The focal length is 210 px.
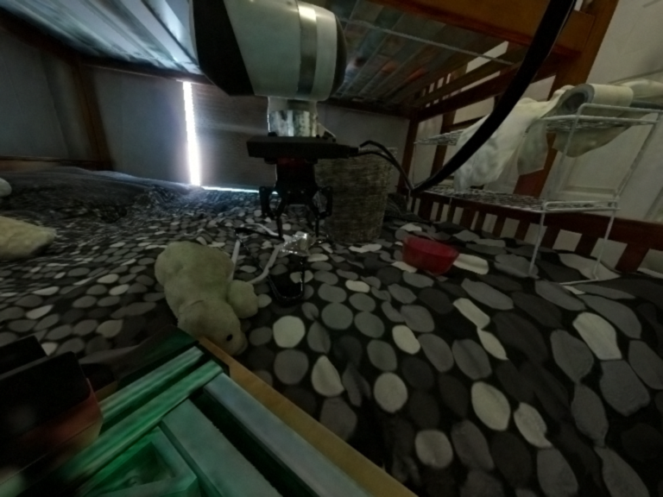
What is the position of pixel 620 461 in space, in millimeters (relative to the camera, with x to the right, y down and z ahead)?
(430, 317, 317)

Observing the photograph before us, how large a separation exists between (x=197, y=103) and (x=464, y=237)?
1710 mm

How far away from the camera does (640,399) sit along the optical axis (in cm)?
34.9

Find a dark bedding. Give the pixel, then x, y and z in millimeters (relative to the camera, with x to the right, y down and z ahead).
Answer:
[59, 185], at (-846, -197, 662)

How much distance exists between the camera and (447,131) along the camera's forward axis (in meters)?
1.378

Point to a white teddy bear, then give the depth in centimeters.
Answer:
(218,306), 24.9 centimeters

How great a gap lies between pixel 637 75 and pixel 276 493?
2100 mm

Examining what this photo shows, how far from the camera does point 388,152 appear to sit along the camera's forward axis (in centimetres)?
28.8

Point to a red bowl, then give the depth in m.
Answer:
(422, 254), 0.430 m

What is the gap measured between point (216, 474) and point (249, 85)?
1.126 feet

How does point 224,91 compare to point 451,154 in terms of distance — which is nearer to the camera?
point 224,91

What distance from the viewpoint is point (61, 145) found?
120.8cm

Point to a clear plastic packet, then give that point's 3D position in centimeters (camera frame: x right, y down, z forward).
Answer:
(294, 246), at (-7.3, -0.4, 42.7)

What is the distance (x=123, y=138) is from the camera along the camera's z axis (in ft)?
4.499

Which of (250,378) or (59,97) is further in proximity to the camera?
(59,97)

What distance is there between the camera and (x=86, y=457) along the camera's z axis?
10.0 centimetres

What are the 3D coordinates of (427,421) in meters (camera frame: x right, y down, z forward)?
(0.117, 0.210, 0.258)

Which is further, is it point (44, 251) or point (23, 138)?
point (23, 138)

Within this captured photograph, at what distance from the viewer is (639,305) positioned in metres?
0.443

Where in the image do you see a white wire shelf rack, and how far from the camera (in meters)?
(501, 198), 0.665 meters

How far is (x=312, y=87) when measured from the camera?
0.909 feet

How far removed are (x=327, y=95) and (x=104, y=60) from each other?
172.0 cm
